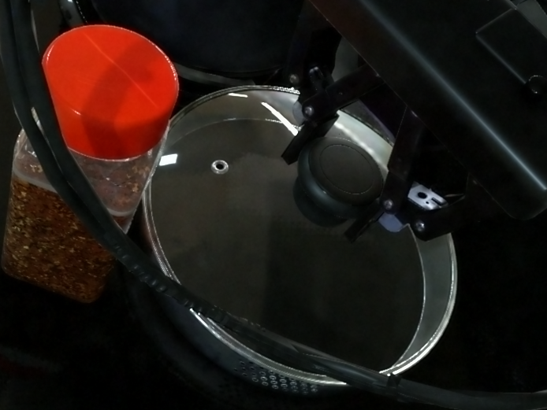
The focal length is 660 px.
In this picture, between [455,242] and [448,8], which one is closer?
[448,8]

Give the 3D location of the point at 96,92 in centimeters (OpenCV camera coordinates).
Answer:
(-6.8, -4.3, 24.5)

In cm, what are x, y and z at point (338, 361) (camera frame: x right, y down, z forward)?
(2.6, 6.5, 28.3)

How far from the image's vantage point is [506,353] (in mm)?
453

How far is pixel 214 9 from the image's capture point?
411 millimetres

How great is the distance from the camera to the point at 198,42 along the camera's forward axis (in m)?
0.434

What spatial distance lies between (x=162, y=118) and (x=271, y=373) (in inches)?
6.39

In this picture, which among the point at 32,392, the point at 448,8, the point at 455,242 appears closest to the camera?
the point at 448,8

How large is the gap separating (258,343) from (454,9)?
0.517ft

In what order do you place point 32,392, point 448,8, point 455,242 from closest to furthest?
point 448,8 < point 32,392 < point 455,242

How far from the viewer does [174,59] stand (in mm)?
451

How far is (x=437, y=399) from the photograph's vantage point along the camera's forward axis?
0.266 m

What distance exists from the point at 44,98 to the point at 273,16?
26.3 cm

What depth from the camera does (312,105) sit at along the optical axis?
13.71 inches

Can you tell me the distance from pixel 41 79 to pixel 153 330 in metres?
0.207

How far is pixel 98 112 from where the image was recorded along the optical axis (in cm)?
24.0

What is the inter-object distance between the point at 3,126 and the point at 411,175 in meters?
0.247

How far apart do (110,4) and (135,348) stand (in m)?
0.232

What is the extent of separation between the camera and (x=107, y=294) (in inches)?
14.32

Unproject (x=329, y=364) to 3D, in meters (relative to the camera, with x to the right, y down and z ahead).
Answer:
(0.022, 0.066, 0.282)

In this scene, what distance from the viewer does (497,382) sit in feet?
1.435
